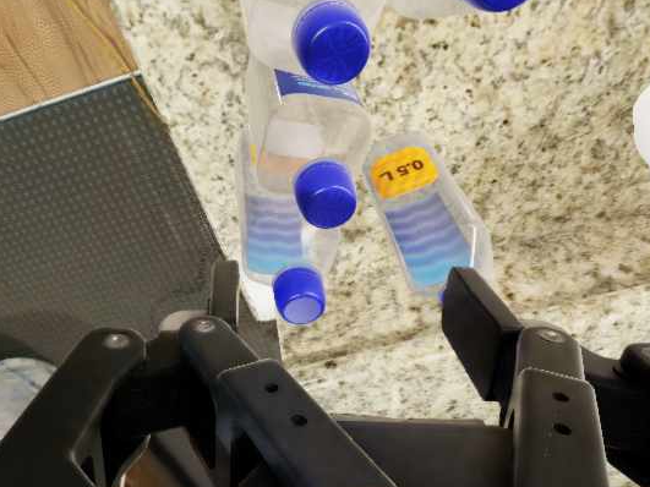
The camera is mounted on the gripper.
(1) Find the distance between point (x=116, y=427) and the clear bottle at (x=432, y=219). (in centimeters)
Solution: approx. 29.6cm
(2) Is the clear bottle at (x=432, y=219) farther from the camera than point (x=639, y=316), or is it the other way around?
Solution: point (x=639, y=316)
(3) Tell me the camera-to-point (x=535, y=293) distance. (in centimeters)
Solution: approx. 52.2cm
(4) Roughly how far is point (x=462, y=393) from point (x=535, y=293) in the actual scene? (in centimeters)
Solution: approx. 11.5cm
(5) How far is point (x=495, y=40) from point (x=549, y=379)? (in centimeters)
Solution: approx. 37.8cm
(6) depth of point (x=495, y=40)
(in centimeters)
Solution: approx. 42.7cm
